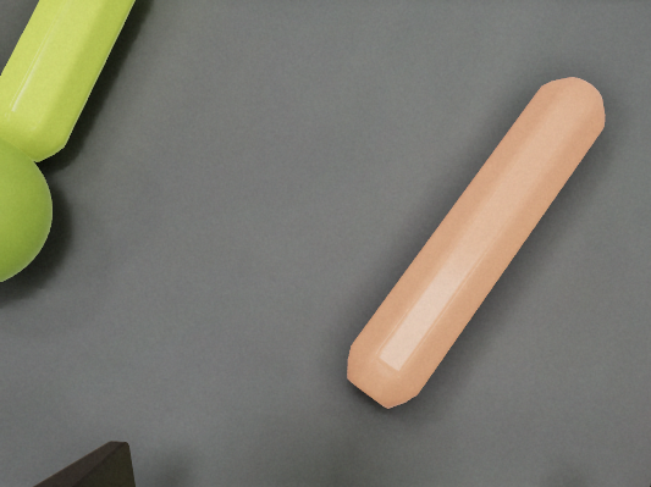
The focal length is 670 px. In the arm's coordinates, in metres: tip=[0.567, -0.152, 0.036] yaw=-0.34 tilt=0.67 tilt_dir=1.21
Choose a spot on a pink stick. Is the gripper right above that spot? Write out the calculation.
Pink stick: pixel (473, 220)
Going straight down, the gripper lands at: (385, 461)
Offset right in the picture ≈ 0.016 m
Offset up in the picture ≈ 0.053 m
Picture right, in the arm's axes = (cos(yaw), sin(yaw)) = (cos(-0.34), sin(-0.34)) = (0.943, -0.333)
Picture up, in the arm's axes = (-sin(yaw), cos(yaw)) = (0.333, 0.943)
Move = offset right × picture right + offset up × picture up = 0.016 × (0.943, -0.333) + 0.053 × (0.333, 0.943) = (0.033, 0.045) m
Target = tip + move = (0.567, -0.152) + (0.033, 0.045) = (0.600, -0.107) m
Length of the move = √(0.033² + 0.045²) = 0.056 m
Lined up (within 0.02 m)? 0.056 ≥ 0.02, so no
